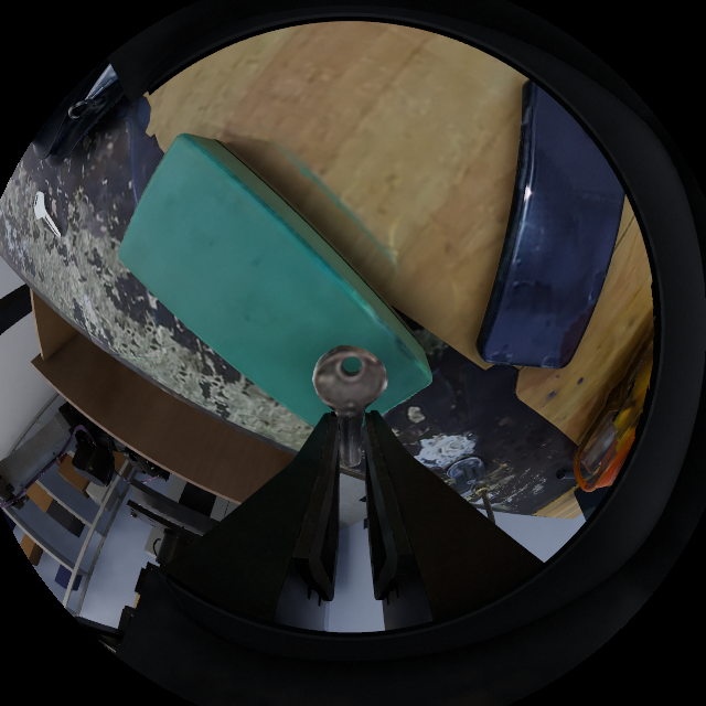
| depth reading for the green box near x=206, y=206 | 7 cm. |
| depth reading for the small silver key near x=332, y=384 | 8 cm. |
| depth reading for the silver lock cylinder near x=479, y=483 | 19 cm. |
| depth reading for the surface at x=565, y=447 | 21 cm. |
| depth reading for the surface at x=474, y=467 | 20 cm. |
